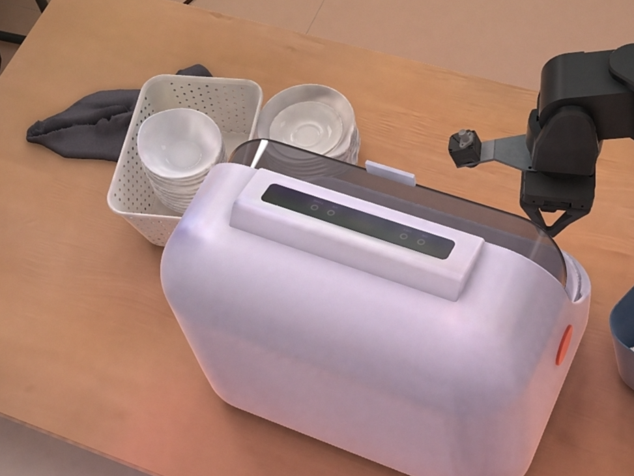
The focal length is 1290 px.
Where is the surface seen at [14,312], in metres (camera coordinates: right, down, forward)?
(-0.355, 0.087, 1.506)

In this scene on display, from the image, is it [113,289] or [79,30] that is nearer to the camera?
[113,289]

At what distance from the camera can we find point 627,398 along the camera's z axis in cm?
134.2

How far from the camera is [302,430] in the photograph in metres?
1.339

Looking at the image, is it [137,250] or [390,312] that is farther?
[137,250]

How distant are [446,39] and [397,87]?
3.399ft

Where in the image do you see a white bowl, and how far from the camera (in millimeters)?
(160,148), 1485 millimeters

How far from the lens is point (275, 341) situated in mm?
1164

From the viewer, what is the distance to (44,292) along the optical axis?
1.515m

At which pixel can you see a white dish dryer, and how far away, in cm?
(325, 247), 114.7 cm

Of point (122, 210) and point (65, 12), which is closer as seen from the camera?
point (122, 210)

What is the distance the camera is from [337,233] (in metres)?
1.143

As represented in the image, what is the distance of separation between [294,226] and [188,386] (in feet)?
1.121

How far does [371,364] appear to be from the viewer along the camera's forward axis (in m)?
1.123

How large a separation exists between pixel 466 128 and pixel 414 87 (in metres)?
0.093

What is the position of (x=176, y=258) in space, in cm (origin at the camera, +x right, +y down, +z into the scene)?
(-13.0, 1.9, 118.7)

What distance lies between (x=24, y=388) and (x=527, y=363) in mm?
616

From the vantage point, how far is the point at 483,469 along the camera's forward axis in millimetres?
1218

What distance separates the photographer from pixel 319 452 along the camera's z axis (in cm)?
136.0
